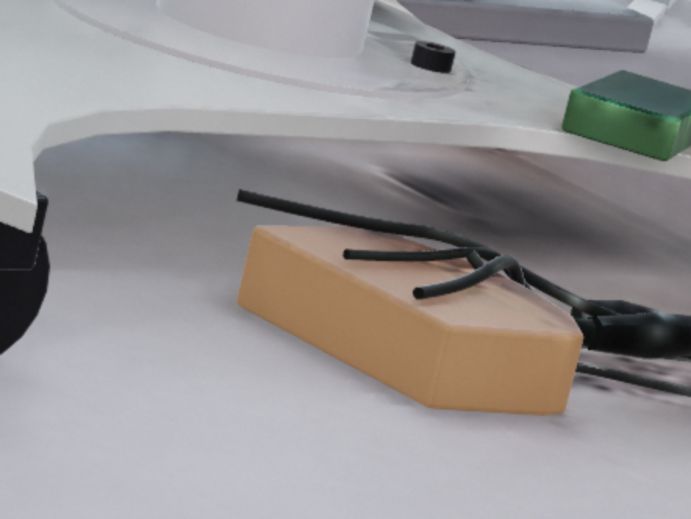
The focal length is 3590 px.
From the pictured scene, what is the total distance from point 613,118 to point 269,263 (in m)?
0.238

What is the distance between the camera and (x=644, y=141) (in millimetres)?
1958

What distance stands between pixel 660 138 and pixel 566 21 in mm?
854

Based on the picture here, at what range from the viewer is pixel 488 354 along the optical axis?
1.756 meters

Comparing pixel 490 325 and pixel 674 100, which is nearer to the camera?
pixel 490 325

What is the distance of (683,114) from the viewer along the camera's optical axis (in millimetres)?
1971

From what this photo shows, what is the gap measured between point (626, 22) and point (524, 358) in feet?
3.636

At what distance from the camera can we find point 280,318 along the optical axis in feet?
6.003

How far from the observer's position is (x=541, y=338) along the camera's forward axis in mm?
1768

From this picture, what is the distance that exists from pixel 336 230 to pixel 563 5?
3.208 feet

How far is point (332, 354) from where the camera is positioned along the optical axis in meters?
1.802

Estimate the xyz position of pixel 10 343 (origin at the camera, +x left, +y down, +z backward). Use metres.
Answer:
(0.154, 0.038, -1.655)

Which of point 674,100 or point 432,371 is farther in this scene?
point 674,100

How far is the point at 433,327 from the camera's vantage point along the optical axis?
174.8cm

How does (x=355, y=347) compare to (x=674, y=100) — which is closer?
(x=355, y=347)

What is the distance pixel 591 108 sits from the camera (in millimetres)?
1965

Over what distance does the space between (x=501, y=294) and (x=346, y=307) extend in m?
0.084

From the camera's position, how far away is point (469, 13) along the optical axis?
2.735m

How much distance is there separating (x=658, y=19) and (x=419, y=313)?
131.8cm

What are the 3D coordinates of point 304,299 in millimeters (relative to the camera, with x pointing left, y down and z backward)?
(21, 20, -1817)

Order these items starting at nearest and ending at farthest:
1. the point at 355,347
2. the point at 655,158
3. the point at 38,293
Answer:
the point at 38,293
the point at 355,347
the point at 655,158

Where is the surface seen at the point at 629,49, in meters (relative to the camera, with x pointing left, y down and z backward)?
(-0.226, -0.168, -2.854)

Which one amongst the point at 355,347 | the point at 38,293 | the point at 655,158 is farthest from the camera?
the point at 655,158
